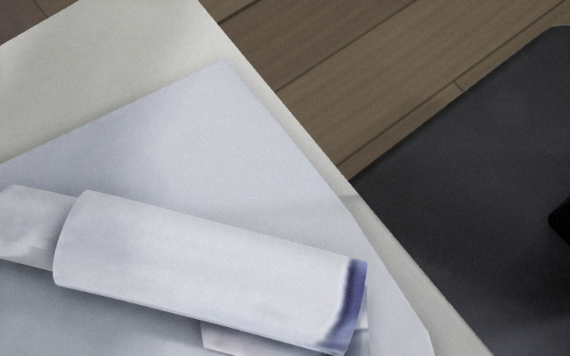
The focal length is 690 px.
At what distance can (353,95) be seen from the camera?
1355 millimetres

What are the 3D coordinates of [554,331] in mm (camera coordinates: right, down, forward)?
(350, 199, 891)

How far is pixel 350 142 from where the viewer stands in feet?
4.311

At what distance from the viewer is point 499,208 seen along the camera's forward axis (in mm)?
950

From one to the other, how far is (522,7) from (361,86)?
1.410 feet

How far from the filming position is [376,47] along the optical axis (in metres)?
1.405

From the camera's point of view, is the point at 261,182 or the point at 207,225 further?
the point at 261,182

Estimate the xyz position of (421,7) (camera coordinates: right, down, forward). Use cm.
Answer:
(29.2, -36.4, 145.9)

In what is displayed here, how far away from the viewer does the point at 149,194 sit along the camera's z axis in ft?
1.234

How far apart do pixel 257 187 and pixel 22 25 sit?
1100 millimetres

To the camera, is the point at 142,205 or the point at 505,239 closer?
the point at 142,205

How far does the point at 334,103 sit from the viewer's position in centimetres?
134.3

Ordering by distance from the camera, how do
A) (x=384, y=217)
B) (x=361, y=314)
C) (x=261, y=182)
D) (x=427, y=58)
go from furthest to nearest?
(x=427, y=58), (x=384, y=217), (x=261, y=182), (x=361, y=314)

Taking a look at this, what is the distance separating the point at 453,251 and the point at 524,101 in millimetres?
273

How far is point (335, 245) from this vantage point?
0.378 m

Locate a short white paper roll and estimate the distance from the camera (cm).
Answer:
(209, 260), 31.2 cm

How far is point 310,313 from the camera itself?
1.028 ft
